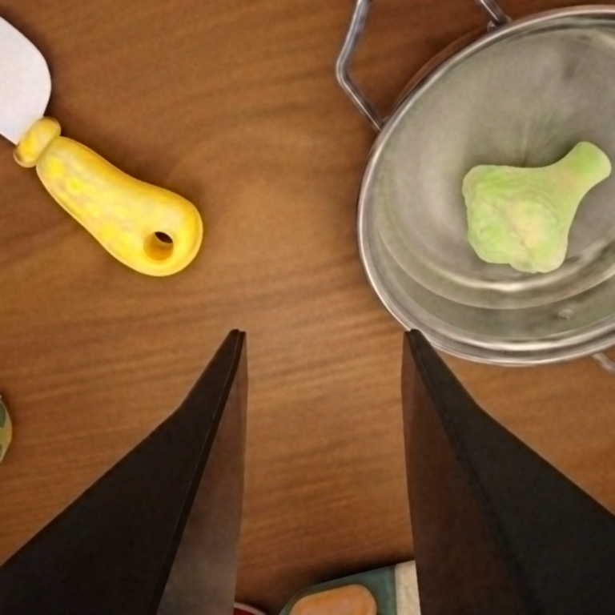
estimated 3D distance, point (485, 289) to the green broccoli at (499, 203) (mm): 51
estimated 3D distance, point (22, 537) to point (183, 476) (mm): 263
estimated 3D distance, the yellow handled toy knife at (136, 214) to point (251, 588) (mm): 213
estimated 3D distance, point (1, 23) to point (220, 508) (mm): 143
point (1, 23) z distance from camera (mm): 172
camera range to the green broccoli at (499, 203) (mm): 174
